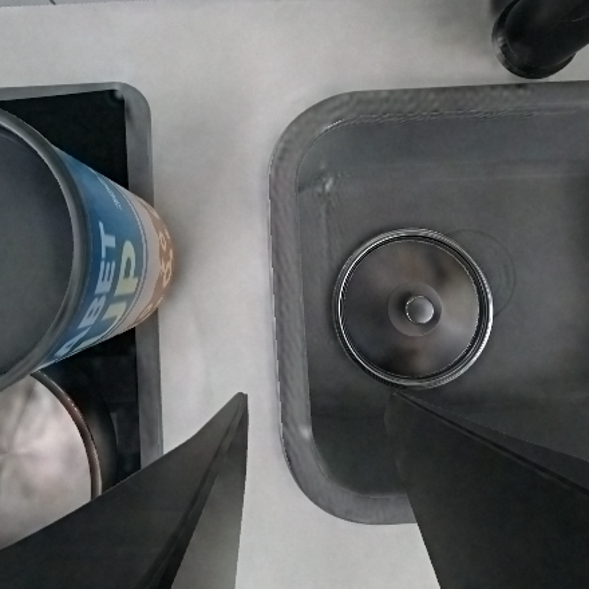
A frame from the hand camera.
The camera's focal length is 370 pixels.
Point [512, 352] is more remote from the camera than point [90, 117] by ten centimetres.
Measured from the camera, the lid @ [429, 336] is twenty-three centimetres away.
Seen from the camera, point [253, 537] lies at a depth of sixteen centimetres.
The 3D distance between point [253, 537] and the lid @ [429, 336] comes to fourteen centimetres.
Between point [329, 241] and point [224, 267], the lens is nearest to point [224, 267].
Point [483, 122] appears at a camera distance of seventeen centimetres.
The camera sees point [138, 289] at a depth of eleven centimetres.
